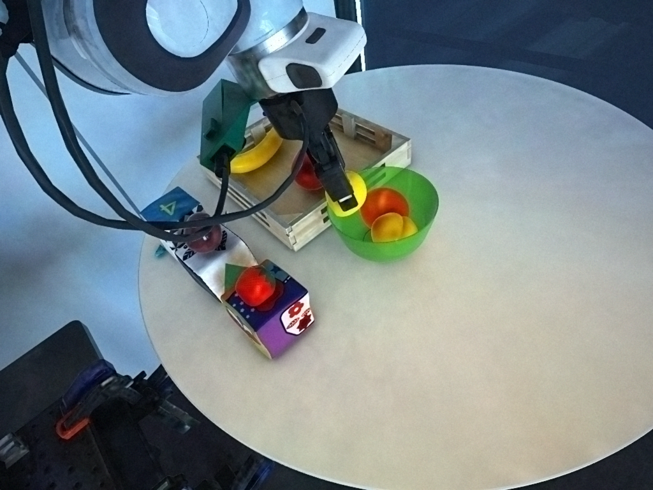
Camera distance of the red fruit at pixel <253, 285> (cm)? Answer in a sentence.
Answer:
I'd say 41.9 cm.
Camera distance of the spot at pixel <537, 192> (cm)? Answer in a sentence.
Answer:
I'd say 59.0 cm.
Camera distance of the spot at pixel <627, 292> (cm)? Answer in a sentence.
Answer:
I'd say 45.9 cm.
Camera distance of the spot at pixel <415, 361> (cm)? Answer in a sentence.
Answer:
I'd say 44.6 cm.
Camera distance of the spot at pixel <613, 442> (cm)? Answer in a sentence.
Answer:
I'd say 36.2 cm.
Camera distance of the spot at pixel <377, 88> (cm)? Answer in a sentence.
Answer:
I'd say 89.1 cm.
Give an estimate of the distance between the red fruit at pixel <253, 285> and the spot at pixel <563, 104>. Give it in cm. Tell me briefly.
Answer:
Roughly 70.9 cm in a straight line.
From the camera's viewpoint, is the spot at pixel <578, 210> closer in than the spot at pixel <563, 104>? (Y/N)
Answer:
Y.
